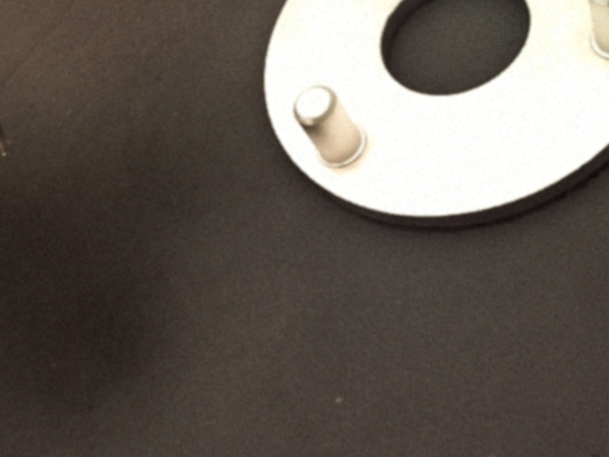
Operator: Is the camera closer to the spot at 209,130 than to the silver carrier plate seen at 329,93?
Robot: No.
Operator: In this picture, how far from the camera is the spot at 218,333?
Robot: The spot at 218,333 has a depth from the camera of 29.5 centimeters.
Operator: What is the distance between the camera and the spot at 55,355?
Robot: By my estimate, the spot at 55,355 is 31.6 centimeters from the camera.
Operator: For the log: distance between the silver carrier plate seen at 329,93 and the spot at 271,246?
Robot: The straight-line distance between the silver carrier plate seen at 329,93 and the spot at 271,246 is 5.6 centimeters.
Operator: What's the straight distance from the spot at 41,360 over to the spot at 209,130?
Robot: The straight-line distance between the spot at 41,360 and the spot at 209,130 is 10.0 centimeters.
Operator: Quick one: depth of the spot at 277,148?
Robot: Looking through the camera, the spot at 277,148 is about 31.9 centimeters away.
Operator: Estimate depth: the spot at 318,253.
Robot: The picture puts the spot at 318,253 at a depth of 29.4 centimeters.
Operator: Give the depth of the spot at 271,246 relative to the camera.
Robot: Seen from the camera, the spot at 271,246 lies at a depth of 30.2 centimeters.
